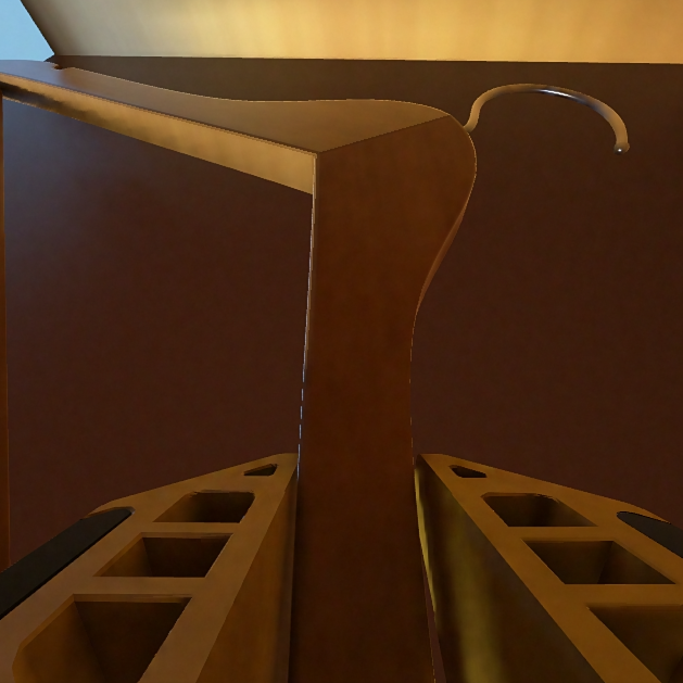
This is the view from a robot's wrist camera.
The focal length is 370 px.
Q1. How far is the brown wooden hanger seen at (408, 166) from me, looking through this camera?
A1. About 105 mm.

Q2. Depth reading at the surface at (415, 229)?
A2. About 94 mm.

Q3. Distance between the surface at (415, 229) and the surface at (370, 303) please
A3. About 26 mm.

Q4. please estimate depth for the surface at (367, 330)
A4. About 79 mm.

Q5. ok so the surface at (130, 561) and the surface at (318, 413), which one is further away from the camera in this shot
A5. The surface at (318, 413).

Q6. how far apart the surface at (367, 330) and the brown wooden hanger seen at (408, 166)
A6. About 57 mm.

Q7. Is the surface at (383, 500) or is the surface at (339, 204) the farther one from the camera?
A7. The surface at (339, 204).

